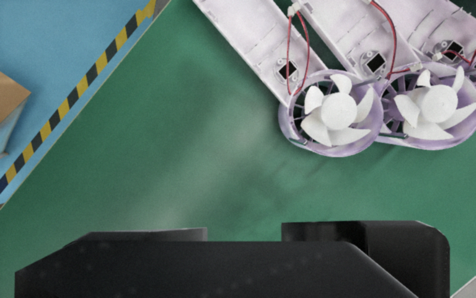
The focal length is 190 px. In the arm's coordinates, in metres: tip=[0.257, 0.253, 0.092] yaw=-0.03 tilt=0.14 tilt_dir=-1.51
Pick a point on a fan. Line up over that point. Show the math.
Fan: pixel (261, 30)
Spot straight below the gripper: (241, 195)
Offset right in the picture ≈ 0.015 m
Offset up in the picture ≈ 0.141 m
Picture right, in the arm's axes = (cos(yaw), sin(yaw)) = (cos(-0.03), sin(-0.03)) = (1.000, -0.030)
Picture up, in the arm's axes = (-sin(yaw), cos(yaw)) = (0.030, 1.000)
Move = offset right × picture right + offset up × picture up = 0.015 × (1.000, -0.030) + 0.141 × (0.030, 1.000) = (0.019, 0.141) m
Goal = tip + move = (0.257, 0.253) + (0.019, 0.141) = (0.276, 0.394) m
Length of the move = √(0.019² + 0.141²) = 0.142 m
Lined up before the move (within 0.02 m)? 0.142 ≥ 0.02, so no
